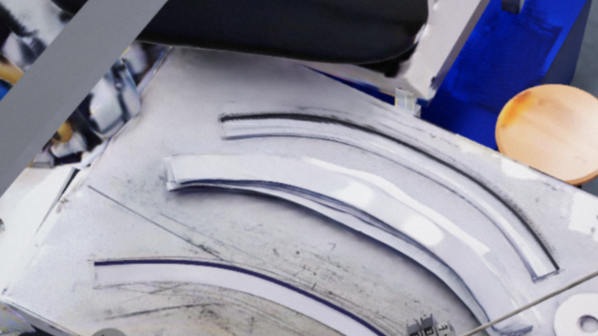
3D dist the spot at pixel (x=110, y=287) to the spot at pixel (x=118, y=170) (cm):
29
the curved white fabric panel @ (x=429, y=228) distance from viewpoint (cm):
450
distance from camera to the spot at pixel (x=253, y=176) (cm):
458
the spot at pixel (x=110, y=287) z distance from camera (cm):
448
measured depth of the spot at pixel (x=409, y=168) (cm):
462
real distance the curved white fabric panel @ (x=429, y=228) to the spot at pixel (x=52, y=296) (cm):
79
